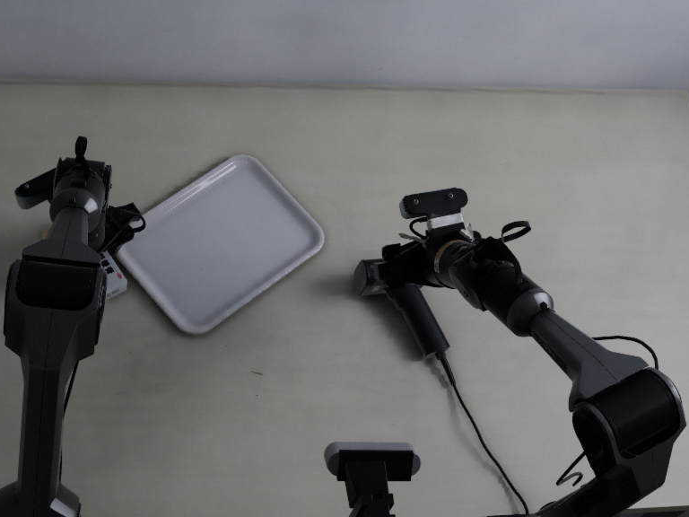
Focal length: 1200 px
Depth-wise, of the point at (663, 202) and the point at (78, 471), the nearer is the point at (78, 471).
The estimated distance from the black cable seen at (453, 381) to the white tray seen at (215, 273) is 0.4 m.
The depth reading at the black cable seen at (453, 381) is 1.7 m.
